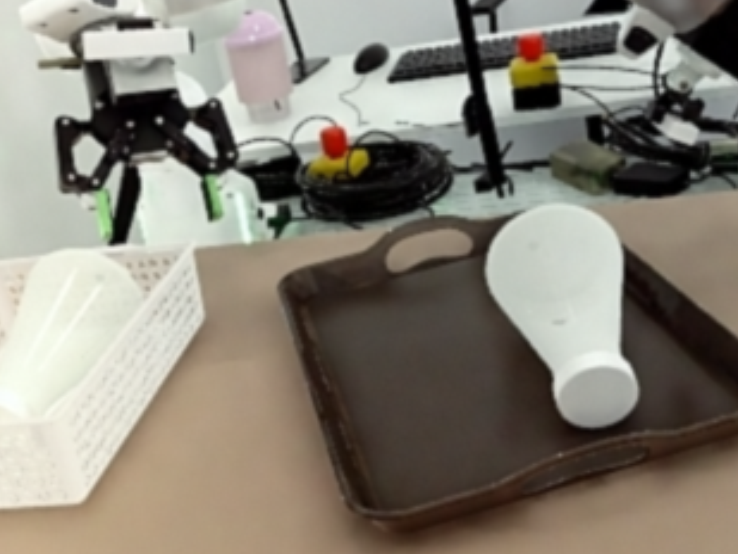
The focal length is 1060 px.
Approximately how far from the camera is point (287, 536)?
26.03 inches

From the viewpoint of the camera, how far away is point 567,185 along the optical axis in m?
1.519

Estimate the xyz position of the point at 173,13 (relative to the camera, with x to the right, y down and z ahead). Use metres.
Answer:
(-0.187, -0.252, 1.005)

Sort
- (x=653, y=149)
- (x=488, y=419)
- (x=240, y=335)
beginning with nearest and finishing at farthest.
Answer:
(x=488, y=419), (x=240, y=335), (x=653, y=149)

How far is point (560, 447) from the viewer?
68.0cm

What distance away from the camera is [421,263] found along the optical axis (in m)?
0.973

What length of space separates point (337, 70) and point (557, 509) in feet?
5.215

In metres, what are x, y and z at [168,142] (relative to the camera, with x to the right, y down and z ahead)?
(-0.169, -0.114, 0.894)

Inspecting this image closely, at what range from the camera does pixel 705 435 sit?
0.647m

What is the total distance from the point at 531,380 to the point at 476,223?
258mm

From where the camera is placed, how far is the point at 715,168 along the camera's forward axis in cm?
127.8

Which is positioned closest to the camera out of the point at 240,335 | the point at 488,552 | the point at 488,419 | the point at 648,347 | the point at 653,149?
the point at 488,552

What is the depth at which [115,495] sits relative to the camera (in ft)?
2.424

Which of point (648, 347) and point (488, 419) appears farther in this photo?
point (648, 347)

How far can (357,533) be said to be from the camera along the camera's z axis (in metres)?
0.650

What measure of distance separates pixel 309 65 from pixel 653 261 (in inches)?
53.90

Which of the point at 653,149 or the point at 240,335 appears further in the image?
the point at 653,149

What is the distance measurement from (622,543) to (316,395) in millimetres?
247

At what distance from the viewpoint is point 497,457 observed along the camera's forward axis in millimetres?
683

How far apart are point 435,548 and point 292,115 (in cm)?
131.9

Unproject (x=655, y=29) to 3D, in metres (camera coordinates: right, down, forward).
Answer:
(0.216, -0.186, 0.782)

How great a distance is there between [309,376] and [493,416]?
0.463 ft

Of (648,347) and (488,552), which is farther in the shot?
(648,347)
